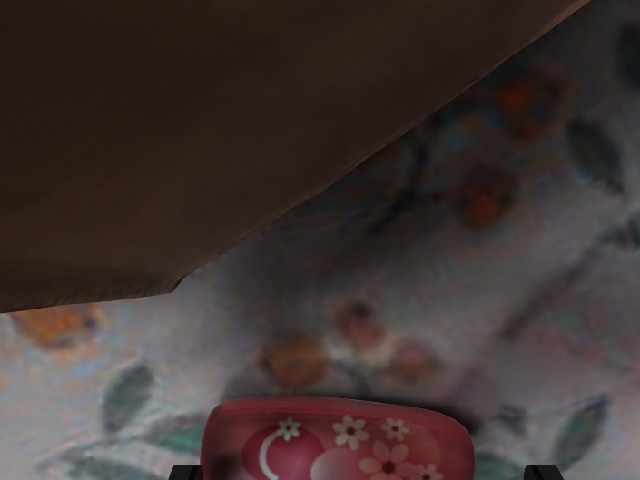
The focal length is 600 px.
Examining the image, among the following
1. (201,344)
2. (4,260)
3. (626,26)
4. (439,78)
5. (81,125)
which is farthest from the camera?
(201,344)

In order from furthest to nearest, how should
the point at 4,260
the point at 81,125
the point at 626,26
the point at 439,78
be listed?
the point at 626,26 → the point at 439,78 → the point at 4,260 → the point at 81,125

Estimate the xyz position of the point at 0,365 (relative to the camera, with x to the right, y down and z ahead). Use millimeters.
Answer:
(-102, 40, 192)

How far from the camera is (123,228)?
122 millimetres

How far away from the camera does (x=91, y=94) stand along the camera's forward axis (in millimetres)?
77

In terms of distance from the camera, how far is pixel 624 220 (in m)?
0.18

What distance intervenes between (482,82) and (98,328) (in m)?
0.14

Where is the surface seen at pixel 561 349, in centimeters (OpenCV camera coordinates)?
(7.8, 3.5, 19.0)

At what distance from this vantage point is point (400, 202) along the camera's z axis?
176mm

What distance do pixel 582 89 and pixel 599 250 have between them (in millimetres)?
49

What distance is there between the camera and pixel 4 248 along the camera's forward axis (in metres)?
0.10

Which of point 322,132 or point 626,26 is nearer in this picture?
point 322,132

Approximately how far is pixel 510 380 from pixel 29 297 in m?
0.14

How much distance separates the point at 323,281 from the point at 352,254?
0.041 ft

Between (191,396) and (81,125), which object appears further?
(191,396)

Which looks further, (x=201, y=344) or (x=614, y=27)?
(x=201, y=344)

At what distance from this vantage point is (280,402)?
18.1cm

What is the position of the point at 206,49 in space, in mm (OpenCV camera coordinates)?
(-15, -25, 79)

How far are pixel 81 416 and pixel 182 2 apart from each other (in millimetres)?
167

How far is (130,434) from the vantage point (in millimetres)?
200

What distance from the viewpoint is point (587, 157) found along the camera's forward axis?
0.565 feet

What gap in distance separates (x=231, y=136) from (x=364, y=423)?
103 mm

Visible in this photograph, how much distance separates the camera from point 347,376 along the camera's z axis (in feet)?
0.63
